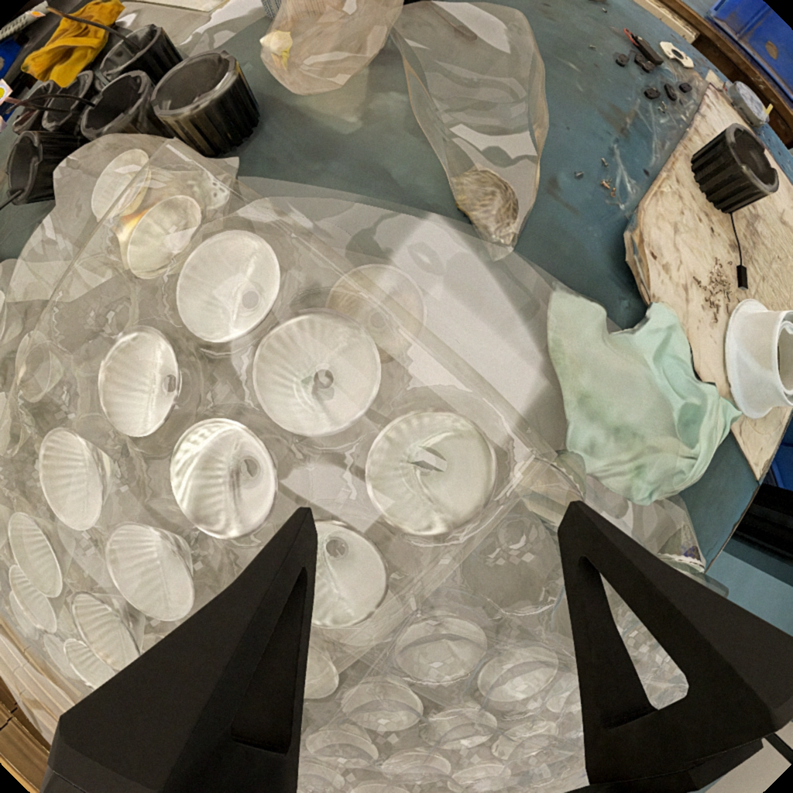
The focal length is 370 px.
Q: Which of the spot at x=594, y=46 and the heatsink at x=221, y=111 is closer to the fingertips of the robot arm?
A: the heatsink at x=221, y=111
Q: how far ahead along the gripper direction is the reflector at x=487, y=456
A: about 0.042 m
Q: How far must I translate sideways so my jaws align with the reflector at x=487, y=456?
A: right: 0.022 m
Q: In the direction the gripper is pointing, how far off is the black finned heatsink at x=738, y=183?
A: about 0.156 m
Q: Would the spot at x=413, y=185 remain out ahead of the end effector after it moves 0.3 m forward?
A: no
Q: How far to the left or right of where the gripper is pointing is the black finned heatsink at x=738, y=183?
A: right: 0.239 m
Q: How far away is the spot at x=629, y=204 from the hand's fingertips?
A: about 0.250 m
